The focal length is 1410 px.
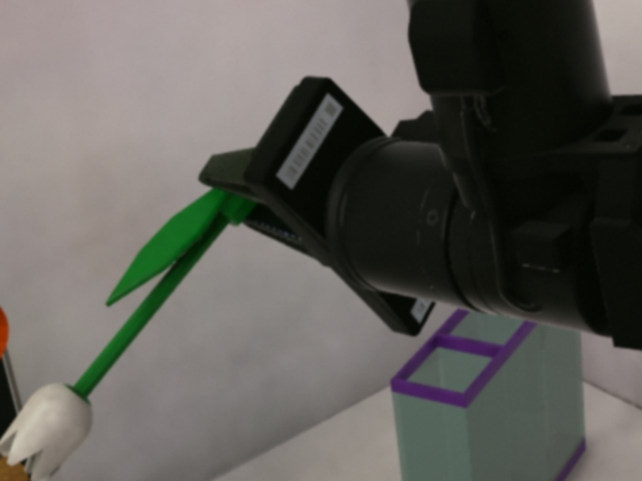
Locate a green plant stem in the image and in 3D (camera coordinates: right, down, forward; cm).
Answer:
(183, 234), at (-5.7, -0.3, 58.4)

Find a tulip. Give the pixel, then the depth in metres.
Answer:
[52,445], 0.567 metres

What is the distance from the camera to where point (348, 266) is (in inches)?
20.47

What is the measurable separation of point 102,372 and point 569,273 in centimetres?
22.7

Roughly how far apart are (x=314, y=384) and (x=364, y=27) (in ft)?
0.889

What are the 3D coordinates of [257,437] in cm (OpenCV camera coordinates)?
(-4.7, 14.6, 104.3)

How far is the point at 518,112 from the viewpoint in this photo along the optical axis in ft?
1.407

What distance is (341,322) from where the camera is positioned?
1.060 metres

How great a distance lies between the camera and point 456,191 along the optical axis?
0.477m

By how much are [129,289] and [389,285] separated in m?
0.122

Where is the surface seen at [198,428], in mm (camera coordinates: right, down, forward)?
(-88, 135, 1005)

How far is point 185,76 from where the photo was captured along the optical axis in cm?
90.8

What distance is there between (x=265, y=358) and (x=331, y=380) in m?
0.071

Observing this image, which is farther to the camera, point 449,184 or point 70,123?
point 70,123

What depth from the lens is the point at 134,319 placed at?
0.587 m

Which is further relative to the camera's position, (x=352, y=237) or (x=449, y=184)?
(x=352, y=237)

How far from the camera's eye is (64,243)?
35.02 inches

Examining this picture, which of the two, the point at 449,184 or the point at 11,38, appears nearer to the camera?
the point at 449,184

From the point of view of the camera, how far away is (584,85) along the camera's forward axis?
1.419 ft
